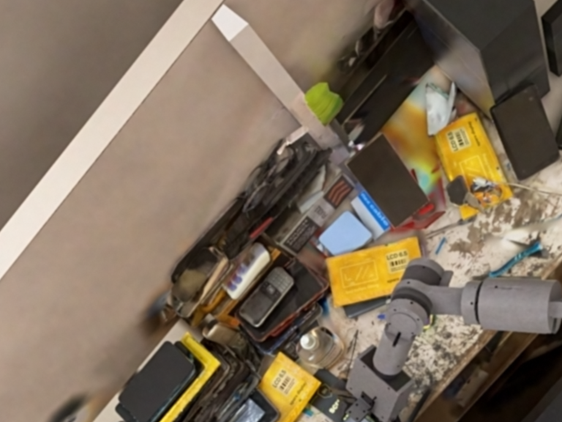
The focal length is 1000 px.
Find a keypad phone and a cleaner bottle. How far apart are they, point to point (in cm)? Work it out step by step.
Keypad phone: pixel (280, 279), depth: about 175.4 cm
Cleaner bottle: pixel (320, 357), depth: about 170.1 cm
Offset in the image plane: about 15.0 cm
Depth offset = 175.4 - 170.1 = 5.3 cm
Distance = sqrt(offset in the image plane^2 + depth offset^2) = sqrt(15.0^2 + 5.3^2) = 15.9 cm
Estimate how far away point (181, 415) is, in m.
1.73
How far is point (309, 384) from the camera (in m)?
1.74
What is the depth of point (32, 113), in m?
2.30
